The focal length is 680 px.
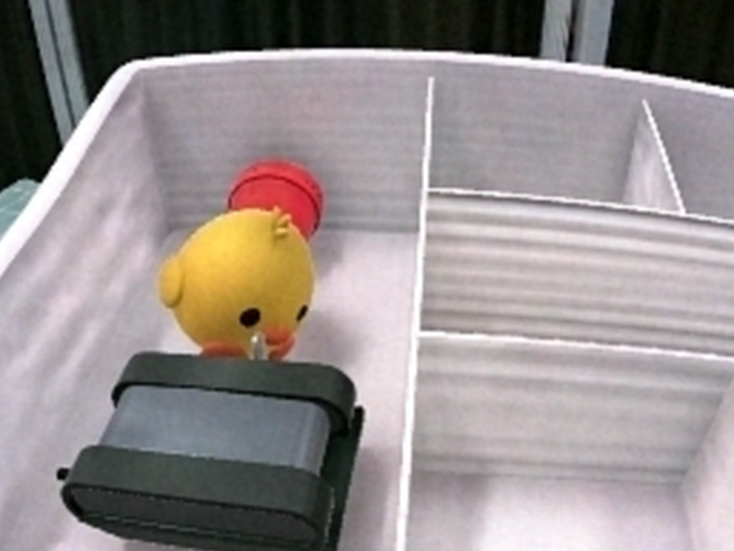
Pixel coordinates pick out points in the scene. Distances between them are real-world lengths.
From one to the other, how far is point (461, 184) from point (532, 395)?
0.303ft

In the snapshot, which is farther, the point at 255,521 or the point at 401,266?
the point at 401,266

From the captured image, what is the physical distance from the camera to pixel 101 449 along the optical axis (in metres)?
0.11

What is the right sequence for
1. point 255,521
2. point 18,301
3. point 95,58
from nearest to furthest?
point 255,521 < point 18,301 < point 95,58

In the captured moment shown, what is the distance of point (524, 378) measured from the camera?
115mm

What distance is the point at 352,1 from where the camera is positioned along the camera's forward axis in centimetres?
67.9

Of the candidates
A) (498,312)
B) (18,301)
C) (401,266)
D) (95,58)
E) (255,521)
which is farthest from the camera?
(95,58)

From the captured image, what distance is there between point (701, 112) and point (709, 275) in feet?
0.18

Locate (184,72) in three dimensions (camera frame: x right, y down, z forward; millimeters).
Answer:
(-51, -59, 186)

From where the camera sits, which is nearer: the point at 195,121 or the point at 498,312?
the point at 498,312

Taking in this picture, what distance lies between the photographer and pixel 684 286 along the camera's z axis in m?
0.15

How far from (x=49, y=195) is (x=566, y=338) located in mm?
129

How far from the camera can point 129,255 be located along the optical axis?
18.4cm

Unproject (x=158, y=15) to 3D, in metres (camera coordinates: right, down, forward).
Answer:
(-0.209, -0.275, 0.654)

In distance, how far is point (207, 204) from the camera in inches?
8.16

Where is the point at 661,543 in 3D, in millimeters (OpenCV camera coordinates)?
(57, 49, 115)

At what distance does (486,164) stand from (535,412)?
92 millimetres

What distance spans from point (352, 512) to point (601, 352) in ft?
0.18

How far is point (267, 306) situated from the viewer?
14.2 centimetres

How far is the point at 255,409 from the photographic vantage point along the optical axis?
0.12 metres

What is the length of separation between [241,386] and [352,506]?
3.2 centimetres

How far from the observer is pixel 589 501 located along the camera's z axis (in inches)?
4.89
